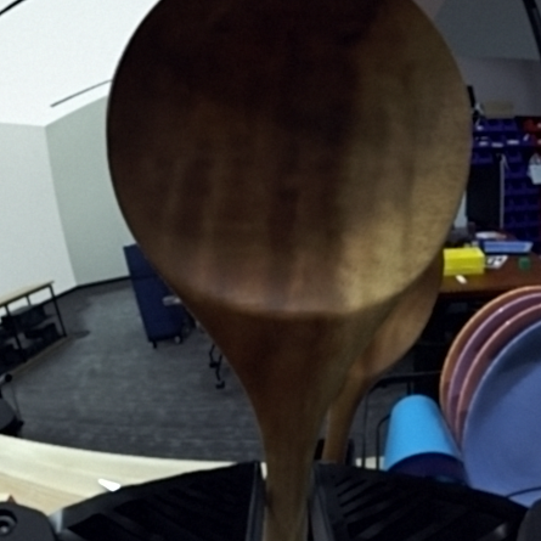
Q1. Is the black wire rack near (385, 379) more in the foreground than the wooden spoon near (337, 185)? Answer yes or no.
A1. No

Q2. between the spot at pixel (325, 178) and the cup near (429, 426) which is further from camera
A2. The cup near (429, 426)

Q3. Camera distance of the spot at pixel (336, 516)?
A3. Around 6.0 cm

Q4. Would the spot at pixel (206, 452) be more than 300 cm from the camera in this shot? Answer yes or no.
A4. No

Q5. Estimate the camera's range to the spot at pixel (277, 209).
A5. Around 7.1 cm

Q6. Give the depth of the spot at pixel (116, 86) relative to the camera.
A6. Around 5.8 cm

